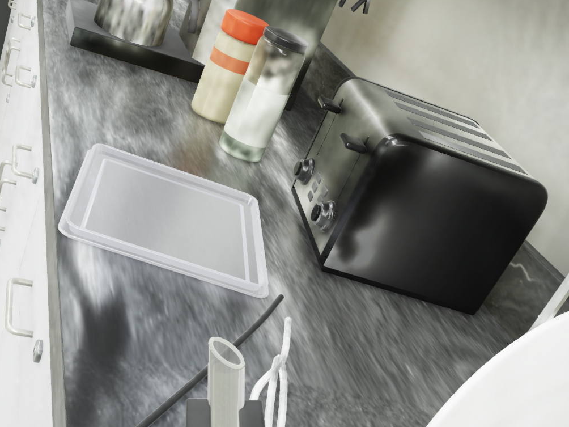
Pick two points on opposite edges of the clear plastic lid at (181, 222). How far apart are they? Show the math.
Real span: about 23.8 cm
Opposite edges: (73, 186), (264, 250)
Span in the image = sqrt((264 - 73)^2 + (250 - 186)^2) = 201 px
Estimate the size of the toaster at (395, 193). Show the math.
Real span: about 31.3 cm
Opposite edges: (301, 159), (524, 240)
Span in the image = sqrt((524 - 301)^2 + (240 - 159)^2) = 237 px
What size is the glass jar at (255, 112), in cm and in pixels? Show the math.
Real span: about 19.8 cm
Opposite edges: (237, 158), (288, 31)
Span in the image = sqrt((288 - 237)^2 + (158 - 31)^2) = 137 px
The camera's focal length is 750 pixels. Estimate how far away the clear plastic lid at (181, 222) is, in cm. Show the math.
Distance = focal length * real span / span in the image = 750 * 23.8 / 201 = 88.8 cm
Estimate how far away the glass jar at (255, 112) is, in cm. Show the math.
Distance = focal length * real span / span in the image = 750 * 19.8 / 137 = 108.4 cm
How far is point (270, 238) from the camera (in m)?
0.963
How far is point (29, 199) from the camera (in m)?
1.141
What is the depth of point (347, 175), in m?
0.923
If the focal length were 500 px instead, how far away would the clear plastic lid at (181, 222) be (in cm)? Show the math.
Distance = focal length * real span / span in the image = 500 * 23.8 / 201 = 59.2 cm
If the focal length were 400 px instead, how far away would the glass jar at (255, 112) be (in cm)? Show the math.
Distance = focal length * real span / span in the image = 400 * 19.8 / 137 = 57.8 cm
